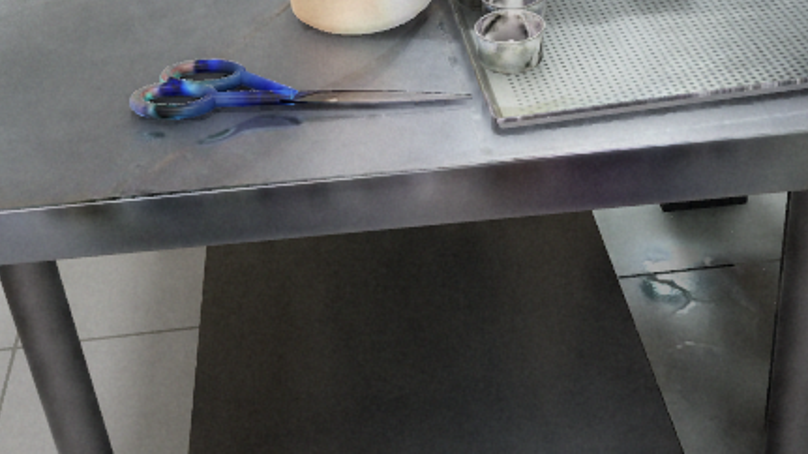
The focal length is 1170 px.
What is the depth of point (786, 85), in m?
0.645
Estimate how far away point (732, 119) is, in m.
0.644
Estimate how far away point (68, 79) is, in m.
0.792
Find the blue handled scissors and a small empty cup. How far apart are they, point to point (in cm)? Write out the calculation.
Blue handled scissors: at (280, 92), depth ≈ 71.8 cm
Small empty cup: at (520, 38), depth ≈ 73.7 cm
Offset in the image plane ≈ 15.6 cm
Depth offset = 73.7 - 71.8 = 1.9 cm
Straight-line distance = √(offset in the image plane² + depth offset²) = √(15.6² + 1.9²) = 15.7 cm
